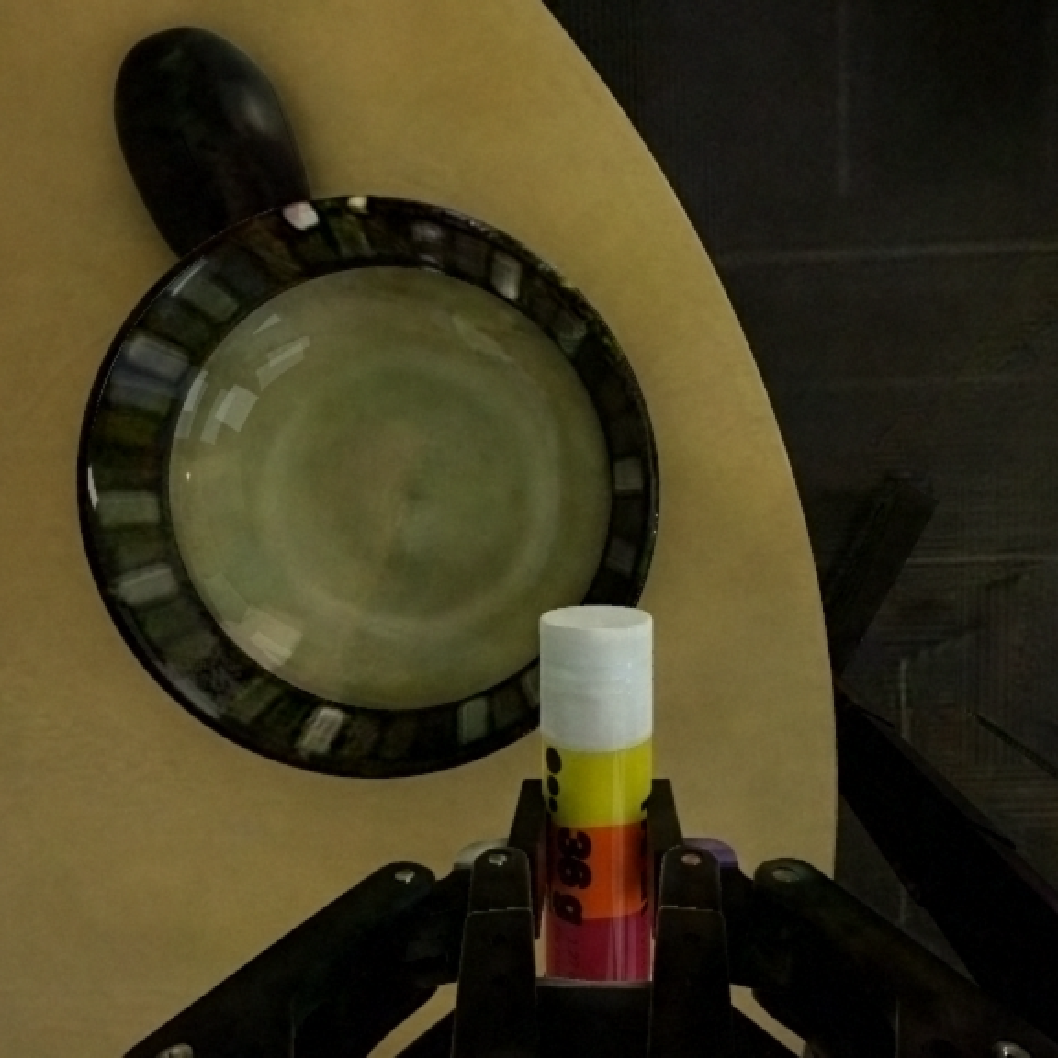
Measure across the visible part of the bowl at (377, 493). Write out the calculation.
Physical span: about 20.1 cm
Edges: (183, 707), (543, 259)
Span in pixels = sqrt((543 - 183)^2 + (707 - 259)^2) = 575 px
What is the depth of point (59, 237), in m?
0.290
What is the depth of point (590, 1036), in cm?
10.3
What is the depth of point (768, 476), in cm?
29.1
